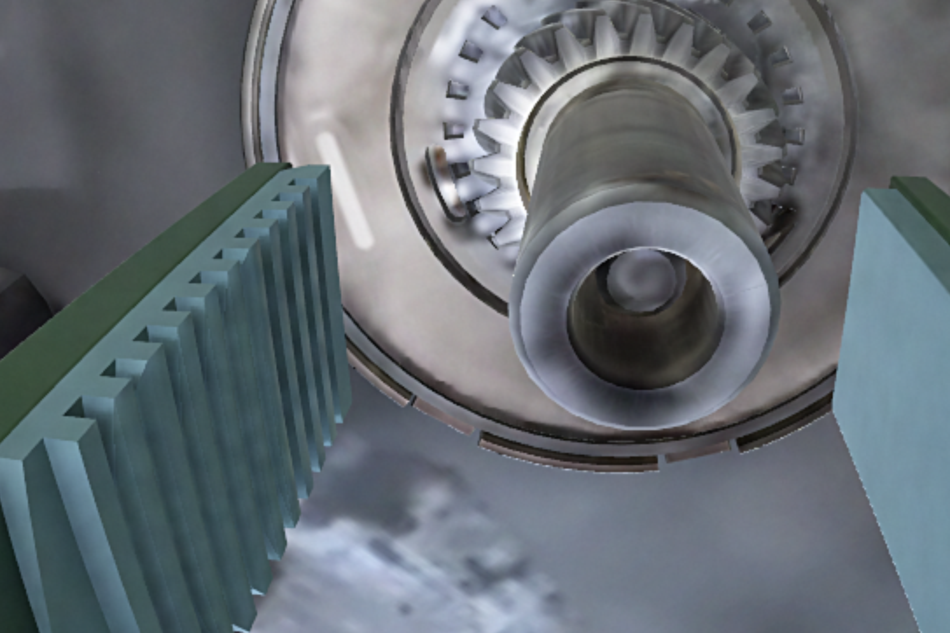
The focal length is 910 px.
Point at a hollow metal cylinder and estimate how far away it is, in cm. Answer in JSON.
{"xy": [679, 355], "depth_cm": 8.6}
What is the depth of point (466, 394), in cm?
16.1
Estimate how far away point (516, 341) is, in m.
0.08
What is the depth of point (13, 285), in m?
0.18
